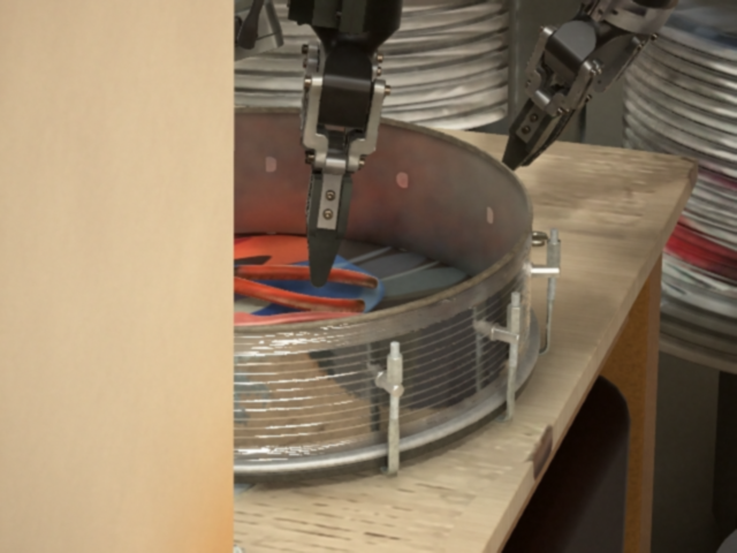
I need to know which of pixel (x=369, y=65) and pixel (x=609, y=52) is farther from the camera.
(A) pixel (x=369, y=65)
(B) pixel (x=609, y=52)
B
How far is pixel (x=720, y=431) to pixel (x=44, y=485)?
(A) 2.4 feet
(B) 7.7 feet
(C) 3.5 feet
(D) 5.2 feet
D
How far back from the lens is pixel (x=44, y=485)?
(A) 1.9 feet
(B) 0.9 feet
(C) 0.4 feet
A
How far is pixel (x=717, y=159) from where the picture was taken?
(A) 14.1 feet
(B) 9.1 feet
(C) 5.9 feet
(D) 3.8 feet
C
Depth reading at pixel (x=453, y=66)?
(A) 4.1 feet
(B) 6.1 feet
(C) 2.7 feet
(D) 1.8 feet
B
